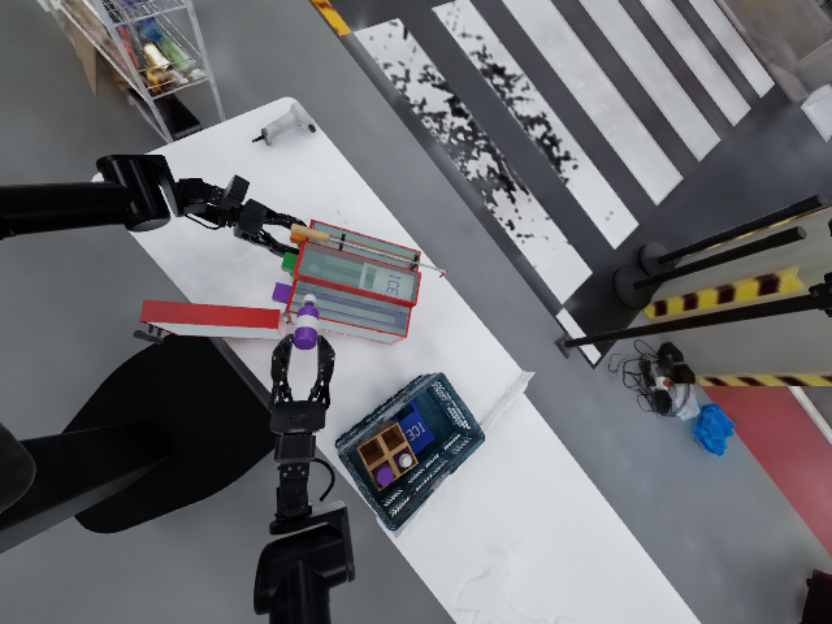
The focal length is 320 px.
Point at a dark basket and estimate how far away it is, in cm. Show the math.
Location: (359, 434)
Edges: (359, 490), (466, 407)
Apparent size = sqrt((466 - 359)**2 + (490 - 407)**2) = 135 px
Physical size ~ 30.5 cm
Depth = focal length * physical size / apparent size = 320 * 30.5 / 135 = 72.3 cm
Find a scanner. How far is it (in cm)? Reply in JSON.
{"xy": [284, 124], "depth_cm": 91.1}
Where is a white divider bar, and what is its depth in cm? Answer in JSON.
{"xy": [527, 375], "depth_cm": 101.7}
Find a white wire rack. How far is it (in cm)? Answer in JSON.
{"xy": [207, 64], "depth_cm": 123.2}
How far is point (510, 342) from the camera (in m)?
1.932
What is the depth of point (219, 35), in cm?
177.3
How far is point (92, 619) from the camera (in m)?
1.135
